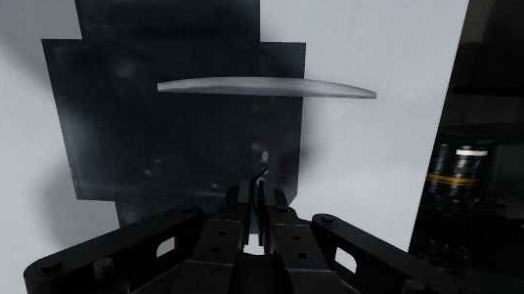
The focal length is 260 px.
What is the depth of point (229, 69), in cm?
15.9
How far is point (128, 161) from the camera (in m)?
0.182
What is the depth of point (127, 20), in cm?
15.5
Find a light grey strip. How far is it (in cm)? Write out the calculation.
Location: (317, 90)
Opposite edges: (162, 82), (369, 89)
Size in pixels = √((369 − 162)² + (89 − 82)²) = 207 px
Physical size ≈ 12.5 cm
Depth = focal length × physical size ÷ size in pixels = 260 × 12.5 ÷ 207 = 15.7 cm
